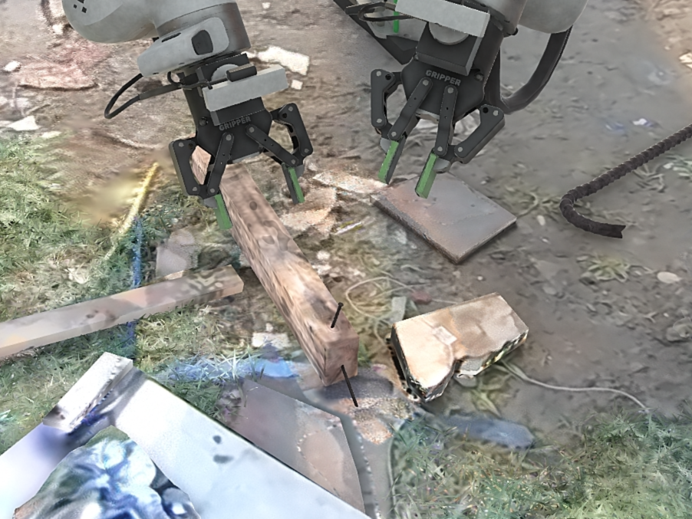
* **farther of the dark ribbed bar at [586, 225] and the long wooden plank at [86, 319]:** dark ribbed bar
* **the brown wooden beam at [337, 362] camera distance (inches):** 39
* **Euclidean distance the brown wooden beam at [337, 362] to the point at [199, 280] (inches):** 7
